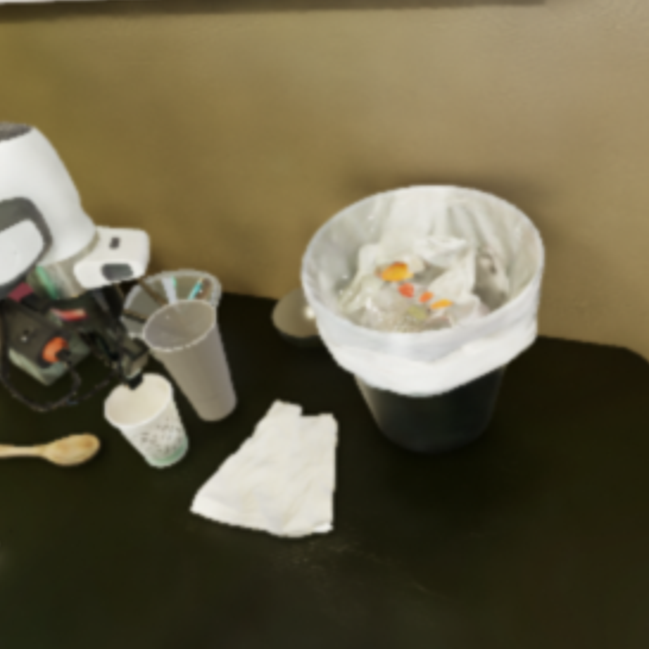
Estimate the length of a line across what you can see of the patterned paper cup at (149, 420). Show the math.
Physical size ~ 7.6 cm
Edge pixels: (130, 440), (173, 398)
Size in pixels = sqrt((173 - 130)**2 + (440 - 398)**2) = 60 px
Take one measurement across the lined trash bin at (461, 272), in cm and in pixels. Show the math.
Physical size ~ 26.8 cm
Edge pixels: (319, 328), (541, 242)
Size in pixels = sqrt((541 - 319)**2 + (328 - 242)**2) = 238 px
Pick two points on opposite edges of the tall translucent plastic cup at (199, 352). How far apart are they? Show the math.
Physical size ~ 17.2 cm
Edge pixels: (166, 307), (235, 401)
Size in pixels = sqrt((235 - 166)**2 + (401 - 307)**2) = 117 px
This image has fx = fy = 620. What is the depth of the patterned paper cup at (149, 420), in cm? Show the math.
Depth = focal length * physical size / size in pixels = 620 * 7.6 / 60 = 78.5 cm
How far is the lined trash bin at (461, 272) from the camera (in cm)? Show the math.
Depth = focal length * physical size / size in pixels = 620 * 26.8 / 238 = 69.8 cm
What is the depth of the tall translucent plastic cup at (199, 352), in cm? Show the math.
Depth = focal length * physical size / size in pixels = 620 * 17.2 / 117 = 91.1 cm
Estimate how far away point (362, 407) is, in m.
0.912
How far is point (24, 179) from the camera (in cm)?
58.1
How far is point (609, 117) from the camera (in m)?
0.712
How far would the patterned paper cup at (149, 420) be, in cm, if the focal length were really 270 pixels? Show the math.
Depth = focal length * physical size / size in pixels = 270 * 7.6 / 60 = 34.2 cm
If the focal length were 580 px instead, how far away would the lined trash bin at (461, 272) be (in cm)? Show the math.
Depth = focal length * physical size / size in pixels = 580 * 26.8 / 238 = 65.3 cm
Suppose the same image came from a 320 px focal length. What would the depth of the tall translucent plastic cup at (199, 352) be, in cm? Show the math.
Depth = focal length * physical size / size in pixels = 320 * 17.2 / 117 = 47.0 cm
